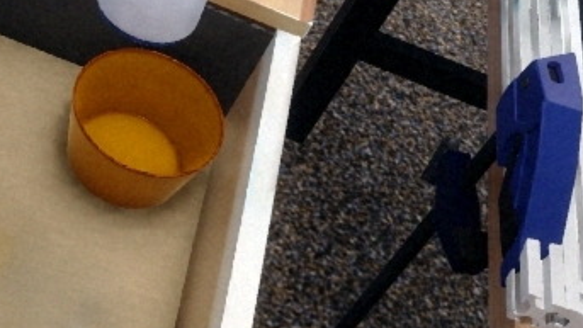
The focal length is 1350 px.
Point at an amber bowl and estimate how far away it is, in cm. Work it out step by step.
Pixel: (136, 160)
Endpoints: (79, 181), (190, 69)
Span in the image = √((190 − 79)² + (181 − 69)²) = 158 px
Physical span ≈ 8.3 cm
Depth = focal length × physical span / span in the image = 1350 × 8.3 / 158 = 70.9 cm
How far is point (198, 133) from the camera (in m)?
0.711
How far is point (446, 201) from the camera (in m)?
0.707
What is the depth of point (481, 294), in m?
1.351
